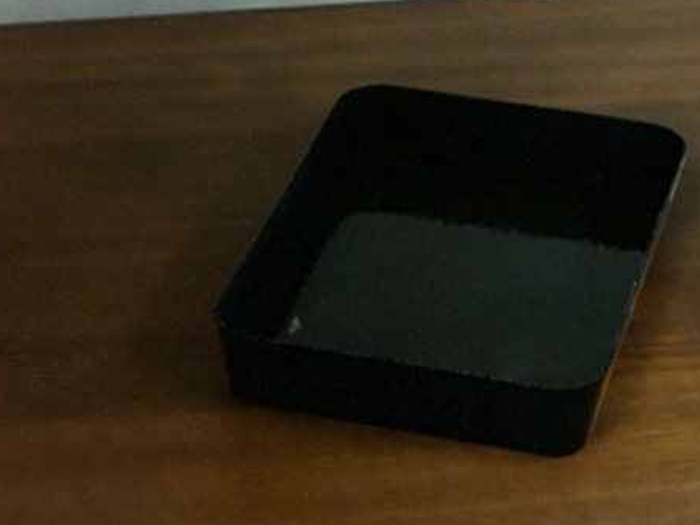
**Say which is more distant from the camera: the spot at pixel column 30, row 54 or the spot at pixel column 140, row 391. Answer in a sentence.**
That would be the spot at pixel column 30, row 54.

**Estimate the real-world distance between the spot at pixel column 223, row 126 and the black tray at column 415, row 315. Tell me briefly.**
Best guess: 0.23 m.

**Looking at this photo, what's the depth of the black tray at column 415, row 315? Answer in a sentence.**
I'd estimate 1.54 m.

